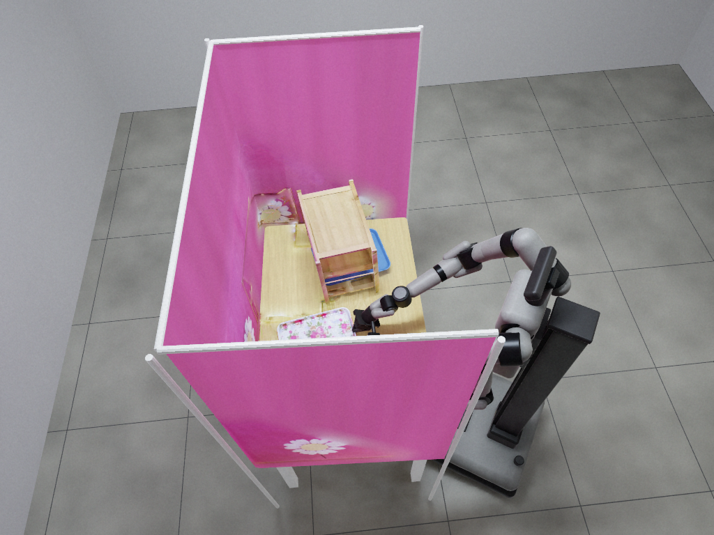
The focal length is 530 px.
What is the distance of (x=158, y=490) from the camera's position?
2.45 m

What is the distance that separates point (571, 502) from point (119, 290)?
2621 mm

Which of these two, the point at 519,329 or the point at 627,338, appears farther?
the point at 627,338

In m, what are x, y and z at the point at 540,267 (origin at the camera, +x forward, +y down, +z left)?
(1.431, 0.001, -0.498)

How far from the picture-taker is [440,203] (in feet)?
11.06

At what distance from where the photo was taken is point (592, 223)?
324.2 centimetres

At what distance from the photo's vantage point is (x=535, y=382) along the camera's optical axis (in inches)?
71.75

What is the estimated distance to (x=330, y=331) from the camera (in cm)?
202.9

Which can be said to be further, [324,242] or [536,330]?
[324,242]

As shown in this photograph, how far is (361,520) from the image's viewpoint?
2355mm

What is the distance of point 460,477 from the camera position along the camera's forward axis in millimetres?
2443

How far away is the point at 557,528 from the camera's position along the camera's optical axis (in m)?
2.31

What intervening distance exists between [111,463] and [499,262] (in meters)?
2.32

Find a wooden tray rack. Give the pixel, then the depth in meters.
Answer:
(354, 242), 1.933 meters

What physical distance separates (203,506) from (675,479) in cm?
216.4

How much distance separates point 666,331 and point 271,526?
224.9 cm

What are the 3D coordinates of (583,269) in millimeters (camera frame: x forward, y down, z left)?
(3060, 10, -1316)
